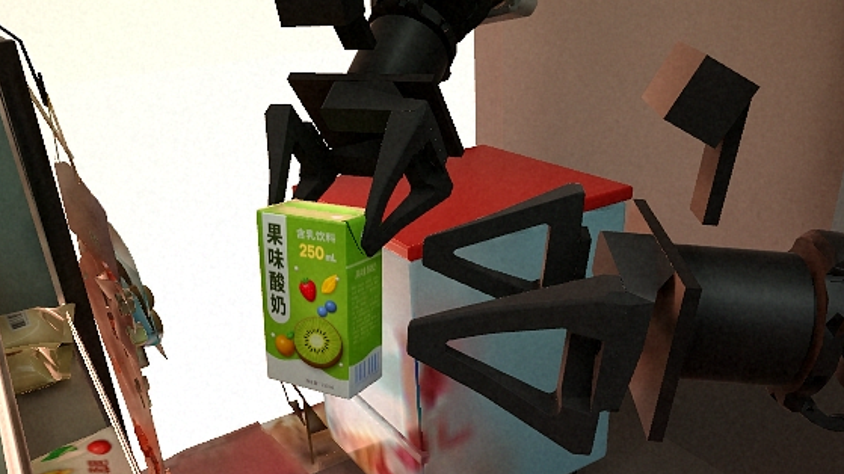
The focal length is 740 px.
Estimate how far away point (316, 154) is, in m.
0.478
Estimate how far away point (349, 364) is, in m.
0.436
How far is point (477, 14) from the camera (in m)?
0.512
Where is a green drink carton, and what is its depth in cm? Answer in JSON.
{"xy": [305, 287], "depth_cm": 43.0}
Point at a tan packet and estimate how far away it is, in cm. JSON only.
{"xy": [46, 372], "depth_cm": 63.5}
